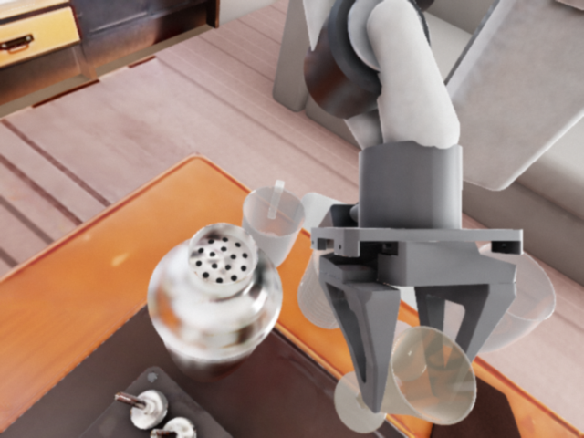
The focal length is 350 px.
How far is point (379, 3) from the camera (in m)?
0.170
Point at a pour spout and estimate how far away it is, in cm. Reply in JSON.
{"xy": [151, 411], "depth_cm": 26.8}
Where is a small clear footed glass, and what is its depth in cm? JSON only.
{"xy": [414, 390], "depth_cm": 21.7}
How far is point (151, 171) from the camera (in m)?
1.298
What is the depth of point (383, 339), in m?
0.172
